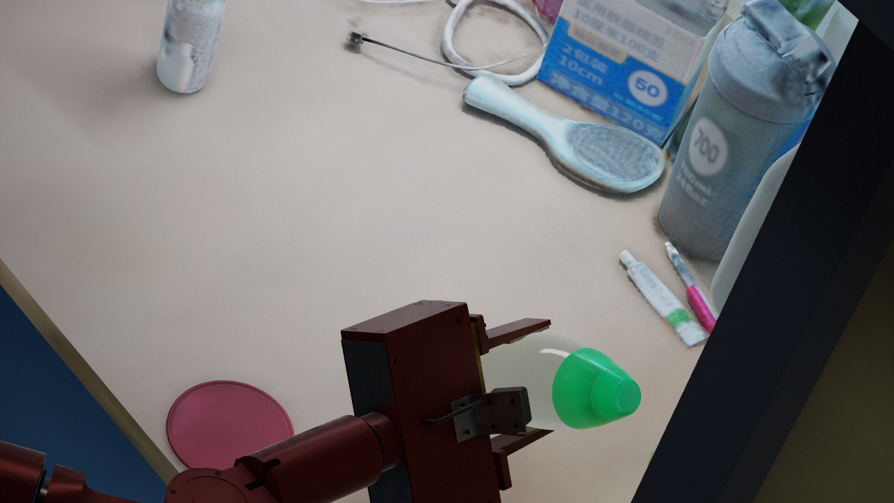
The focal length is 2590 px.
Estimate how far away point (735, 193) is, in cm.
197.2
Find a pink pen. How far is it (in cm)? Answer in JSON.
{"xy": [707, 323], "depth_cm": 197.6}
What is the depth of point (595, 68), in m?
2.09
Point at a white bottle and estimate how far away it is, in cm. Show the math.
Position in the image: (192, 53)
Edges: (161, 38), (215, 49)
Apparent size = sqrt((215 - 161)^2 + (49 - 38)^2) = 55 px
True size: about 4.3 cm
Distance = focal length * true size / apparent size = 2590 * 4.3 / 55 = 202.5 cm
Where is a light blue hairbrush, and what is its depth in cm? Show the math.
Position in the image: (601, 156)
Edges: (463, 100), (659, 177)
Apparent size = sqrt((659 - 463)^2 + (177 - 100)^2) = 211 px
True size: about 16.8 cm
Distance = focal length * true size / apparent size = 2590 * 16.8 / 211 = 206.2 cm
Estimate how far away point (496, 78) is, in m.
2.09
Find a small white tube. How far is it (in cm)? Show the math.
Position in the image: (663, 300)
Edges: (620, 253), (698, 342)
Apparent size = sqrt((698 - 620)^2 + (342 - 253)^2) = 118 px
True size: about 9.5 cm
Distance = focal length * true size / apparent size = 2590 * 9.5 / 118 = 208.5 cm
